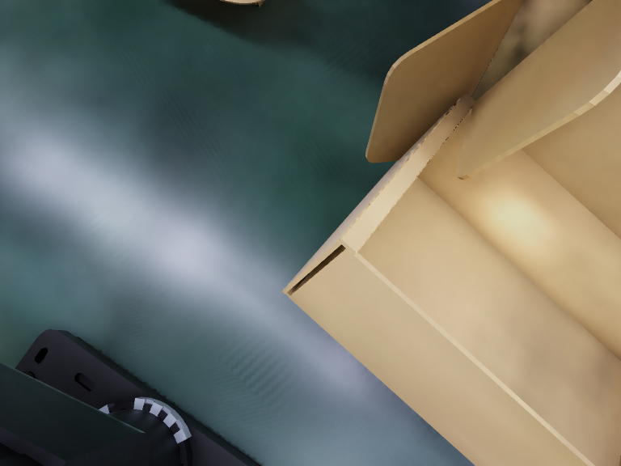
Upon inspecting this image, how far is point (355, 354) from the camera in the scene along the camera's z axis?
0.17m

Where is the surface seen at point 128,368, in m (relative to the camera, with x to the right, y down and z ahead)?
(-0.123, 0.091, 0.273)

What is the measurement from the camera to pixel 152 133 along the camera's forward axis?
1.063 ft

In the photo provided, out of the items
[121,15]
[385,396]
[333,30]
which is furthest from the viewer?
[121,15]

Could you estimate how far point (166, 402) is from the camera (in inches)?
9.81

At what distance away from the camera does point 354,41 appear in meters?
0.33

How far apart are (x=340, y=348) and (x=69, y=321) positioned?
192 mm

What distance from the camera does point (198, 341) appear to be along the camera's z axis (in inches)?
10.80

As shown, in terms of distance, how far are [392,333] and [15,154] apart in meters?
0.34

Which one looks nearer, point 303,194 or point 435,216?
point 435,216

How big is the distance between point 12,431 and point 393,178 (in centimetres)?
13.8

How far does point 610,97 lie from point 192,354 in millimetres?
261

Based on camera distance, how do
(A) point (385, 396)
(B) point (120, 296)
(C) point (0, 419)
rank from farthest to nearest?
1. (B) point (120, 296)
2. (A) point (385, 396)
3. (C) point (0, 419)

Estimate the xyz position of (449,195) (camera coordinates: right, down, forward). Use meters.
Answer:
(0.078, -0.021, 0.226)

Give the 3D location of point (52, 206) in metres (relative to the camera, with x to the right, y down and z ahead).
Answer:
(-0.199, -0.020, 0.312)

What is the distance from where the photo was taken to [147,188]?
310 mm

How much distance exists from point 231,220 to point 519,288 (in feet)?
0.63

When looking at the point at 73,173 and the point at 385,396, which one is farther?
the point at 73,173

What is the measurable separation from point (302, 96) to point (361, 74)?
0.05 metres

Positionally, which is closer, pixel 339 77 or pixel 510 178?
pixel 510 178

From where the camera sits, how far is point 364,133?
0.31m

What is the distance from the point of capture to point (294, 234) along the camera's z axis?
29.0 centimetres

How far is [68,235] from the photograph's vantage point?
0.30 metres
